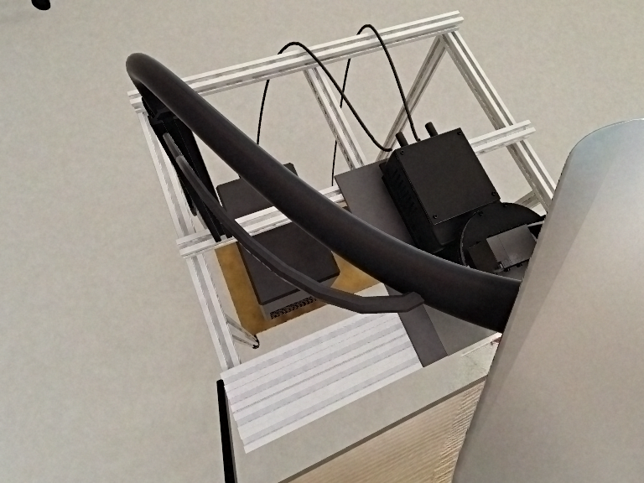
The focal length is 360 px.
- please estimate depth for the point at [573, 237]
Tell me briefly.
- 67 mm or so.
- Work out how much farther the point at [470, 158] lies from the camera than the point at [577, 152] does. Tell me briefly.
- Looks like 324 mm.
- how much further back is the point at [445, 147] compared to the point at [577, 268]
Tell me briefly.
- Something like 340 mm.
